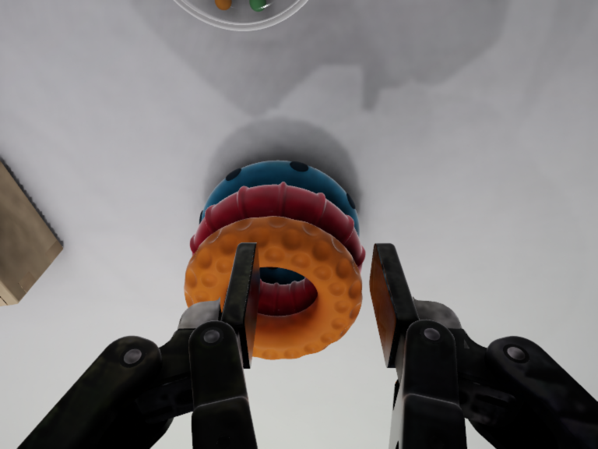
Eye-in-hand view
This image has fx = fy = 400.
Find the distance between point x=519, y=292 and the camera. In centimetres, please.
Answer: roughly 28.7 centimetres
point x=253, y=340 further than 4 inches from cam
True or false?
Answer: true
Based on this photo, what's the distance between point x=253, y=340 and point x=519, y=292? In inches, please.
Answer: roughly 9.2 inches
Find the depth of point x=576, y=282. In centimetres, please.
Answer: roughly 28.0 centimetres
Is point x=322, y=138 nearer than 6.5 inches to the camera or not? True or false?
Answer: false
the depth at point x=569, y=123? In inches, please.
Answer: roughly 8.5 inches
